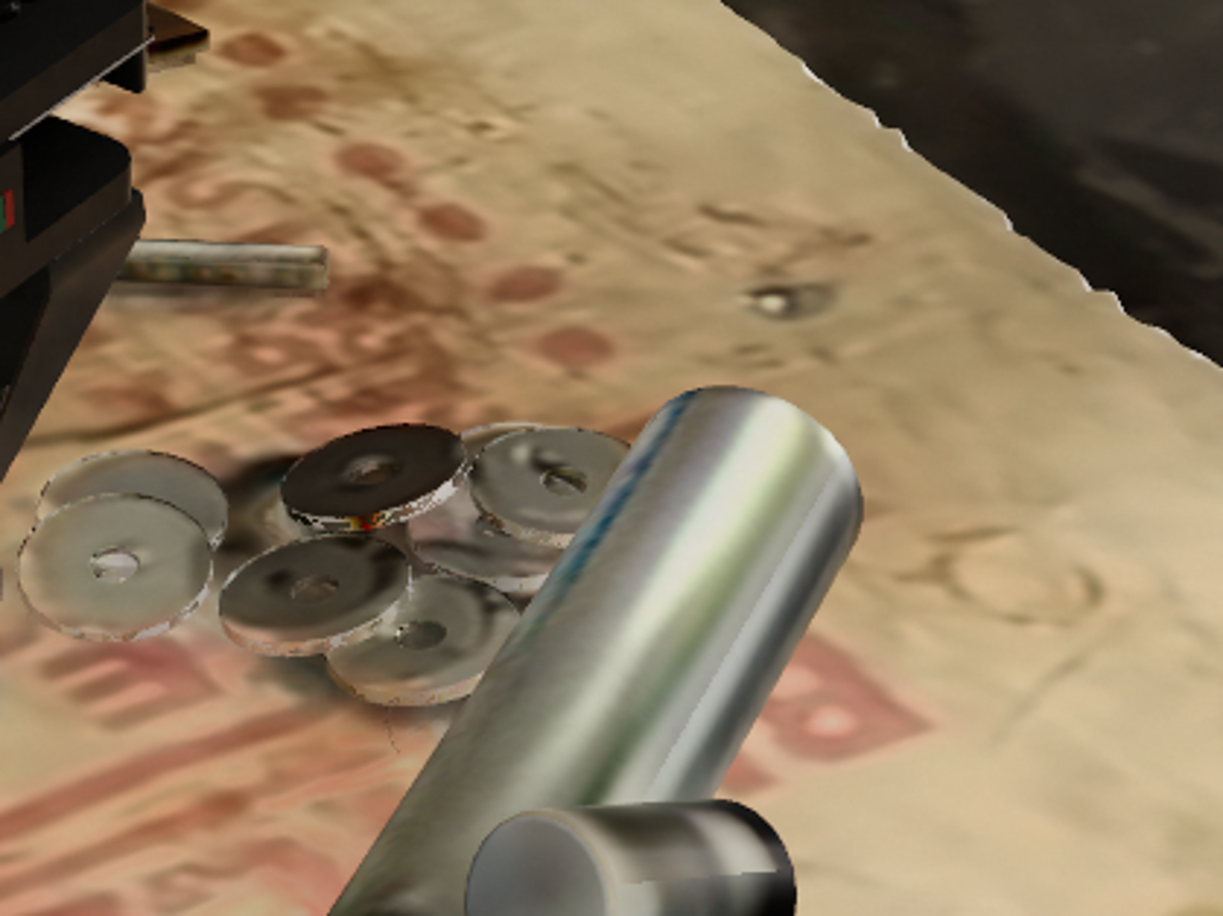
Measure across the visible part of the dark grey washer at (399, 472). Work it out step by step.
True size: about 2.8 cm
Opposite edges: (280, 496), (466, 459)
Size in the image = sqrt((466 - 280)^2 + (496 - 459)^2) = 190 px
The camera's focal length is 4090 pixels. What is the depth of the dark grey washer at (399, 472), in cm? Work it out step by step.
Depth = focal length * true size / size in the image = 4090 * 2.8 / 190 = 60.3 cm
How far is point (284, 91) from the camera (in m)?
0.709
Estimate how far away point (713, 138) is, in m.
0.700
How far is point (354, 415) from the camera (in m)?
0.632
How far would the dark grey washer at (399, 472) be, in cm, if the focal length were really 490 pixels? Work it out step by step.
Depth = focal length * true size / size in the image = 490 * 2.8 / 190 = 7.2 cm
